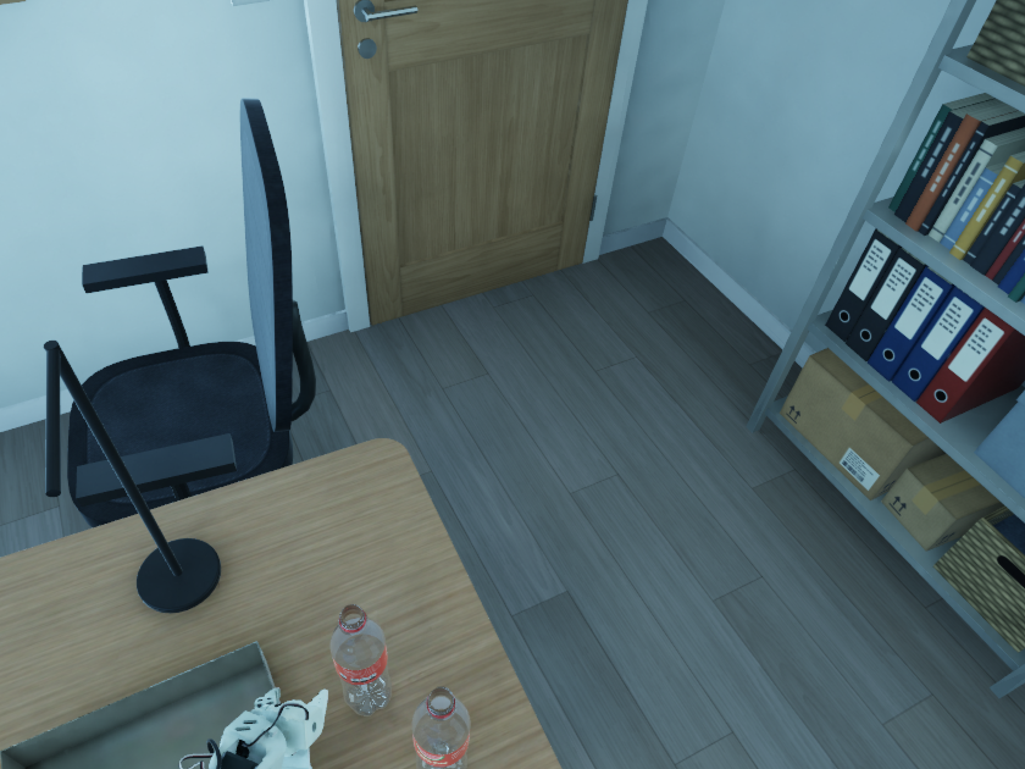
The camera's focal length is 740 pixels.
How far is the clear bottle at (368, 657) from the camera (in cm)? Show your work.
True size: about 6.2 cm
Endpoints: (335, 666), (387, 653)
Size in the image = sqrt((387 - 335)^2 + (666 - 653)^2) = 54 px
Distance from the camera = focal length * true size / size in the image = 740 * 6.2 / 54 = 85.0 cm
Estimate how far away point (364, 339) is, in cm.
250.9
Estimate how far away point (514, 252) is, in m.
2.601
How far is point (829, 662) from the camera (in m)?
1.813
